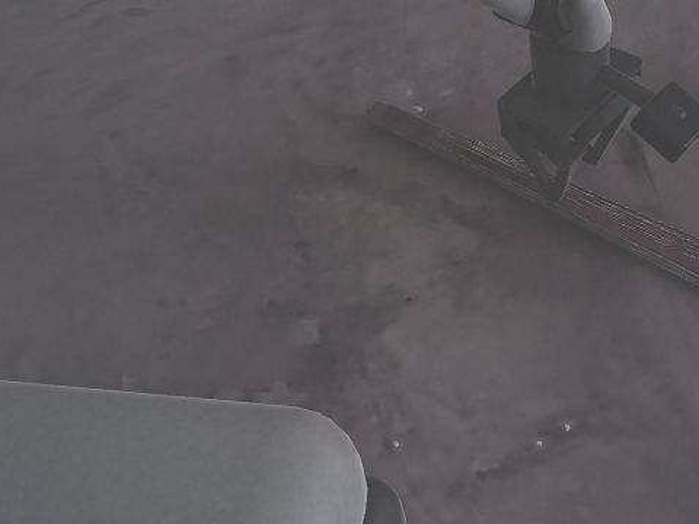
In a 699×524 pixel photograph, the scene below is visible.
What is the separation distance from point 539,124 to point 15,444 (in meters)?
0.411

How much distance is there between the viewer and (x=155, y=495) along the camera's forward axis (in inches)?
18.42

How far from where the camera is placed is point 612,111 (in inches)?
28.27

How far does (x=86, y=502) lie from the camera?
472mm

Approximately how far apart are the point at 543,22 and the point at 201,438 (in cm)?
33.9

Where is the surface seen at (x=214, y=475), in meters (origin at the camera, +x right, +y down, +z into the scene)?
(-0.065, 0.103, 0.469)

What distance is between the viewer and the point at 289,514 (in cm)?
45.3

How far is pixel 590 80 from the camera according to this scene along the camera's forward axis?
0.685 metres

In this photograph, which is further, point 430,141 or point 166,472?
point 430,141

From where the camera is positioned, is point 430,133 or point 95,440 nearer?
point 95,440

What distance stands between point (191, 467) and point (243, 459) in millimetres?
26

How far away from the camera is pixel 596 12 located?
61.5 centimetres

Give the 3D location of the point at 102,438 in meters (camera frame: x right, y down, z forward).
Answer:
(-0.126, 0.091, 0.498)

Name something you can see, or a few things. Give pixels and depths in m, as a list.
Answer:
- long dark grooved strip (618, 224): 0.773 m

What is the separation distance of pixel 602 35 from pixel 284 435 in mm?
361

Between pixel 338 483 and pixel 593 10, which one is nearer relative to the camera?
pixel 338 483

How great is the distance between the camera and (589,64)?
0.674m

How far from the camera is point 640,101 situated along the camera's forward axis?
668 millimetres
